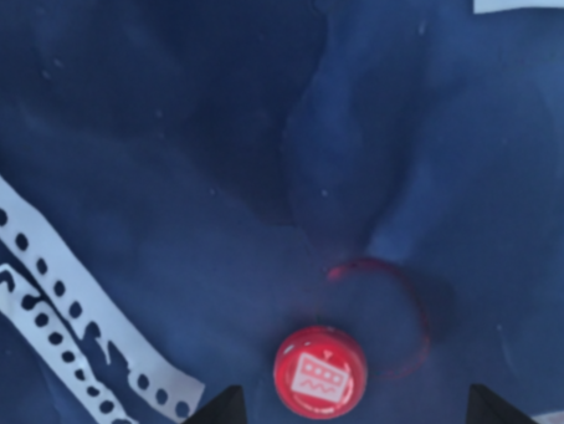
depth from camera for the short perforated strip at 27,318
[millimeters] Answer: Roughly 177mm from the viewpoint.
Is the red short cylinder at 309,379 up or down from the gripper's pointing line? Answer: Move the gripper down.
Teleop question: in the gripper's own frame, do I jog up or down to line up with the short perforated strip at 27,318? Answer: Move the gripper down.
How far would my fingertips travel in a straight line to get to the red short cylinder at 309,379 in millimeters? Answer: Around 61mm, I'd say.
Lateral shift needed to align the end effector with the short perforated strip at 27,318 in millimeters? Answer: About 124mm to the left.
